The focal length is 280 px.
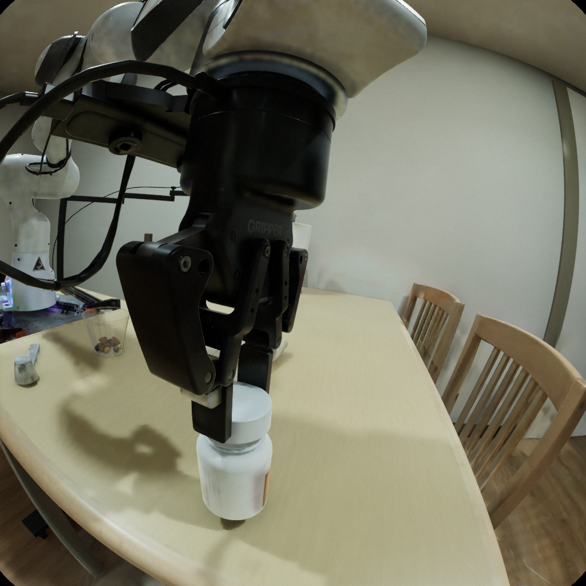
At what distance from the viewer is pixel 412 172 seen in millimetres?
1229

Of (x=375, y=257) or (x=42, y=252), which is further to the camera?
(x=375, y=257)

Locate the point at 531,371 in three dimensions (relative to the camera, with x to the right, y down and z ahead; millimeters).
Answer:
(454, 149, 377)

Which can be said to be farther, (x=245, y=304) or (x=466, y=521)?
(x=466, y=521)

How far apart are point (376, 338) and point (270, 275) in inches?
23.43

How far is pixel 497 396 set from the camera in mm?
471

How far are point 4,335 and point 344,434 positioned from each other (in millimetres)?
656

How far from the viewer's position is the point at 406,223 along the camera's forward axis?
50.36 inches

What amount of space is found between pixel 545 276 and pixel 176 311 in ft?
5.790

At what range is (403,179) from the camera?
124.7cm

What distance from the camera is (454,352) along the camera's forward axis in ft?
4.274

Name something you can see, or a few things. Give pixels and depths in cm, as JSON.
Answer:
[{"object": "clear cup", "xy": [111, 334], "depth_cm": 37.6}, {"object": "grey measuring scoop", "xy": [23, 376], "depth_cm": 23.8}]

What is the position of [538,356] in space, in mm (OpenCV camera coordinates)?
(461, 120, 371)

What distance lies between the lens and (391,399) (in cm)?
38.8

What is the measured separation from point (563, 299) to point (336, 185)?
4.867 ft

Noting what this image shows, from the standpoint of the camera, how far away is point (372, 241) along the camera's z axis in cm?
133.7

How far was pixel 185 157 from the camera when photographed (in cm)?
10.9

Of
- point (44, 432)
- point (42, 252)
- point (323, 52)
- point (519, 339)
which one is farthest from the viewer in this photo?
point (42, 252)
